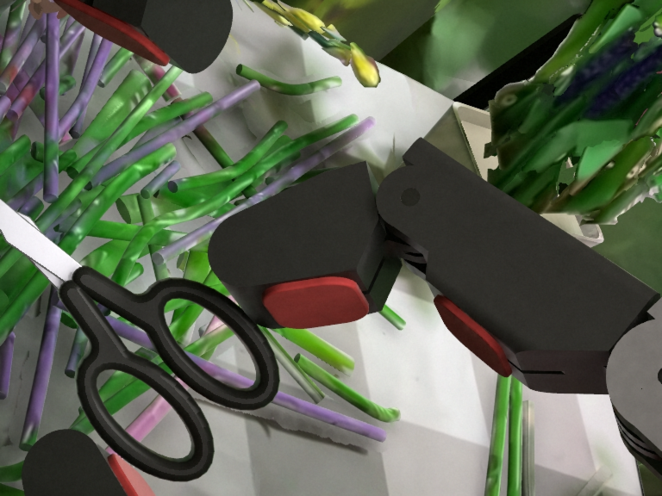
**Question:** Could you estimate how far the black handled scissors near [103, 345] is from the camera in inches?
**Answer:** 22.2

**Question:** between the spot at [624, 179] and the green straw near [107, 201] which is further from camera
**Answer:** spot at [624, 179]

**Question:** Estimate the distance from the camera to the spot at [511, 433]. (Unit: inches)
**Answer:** 35.1

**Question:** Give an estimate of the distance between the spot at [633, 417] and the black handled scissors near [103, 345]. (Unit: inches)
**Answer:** 6.7

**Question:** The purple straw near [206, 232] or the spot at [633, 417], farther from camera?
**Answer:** purple straw near [206, 232]

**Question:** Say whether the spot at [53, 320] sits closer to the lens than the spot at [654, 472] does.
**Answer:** No

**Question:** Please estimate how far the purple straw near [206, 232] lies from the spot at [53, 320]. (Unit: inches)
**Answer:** 3.8

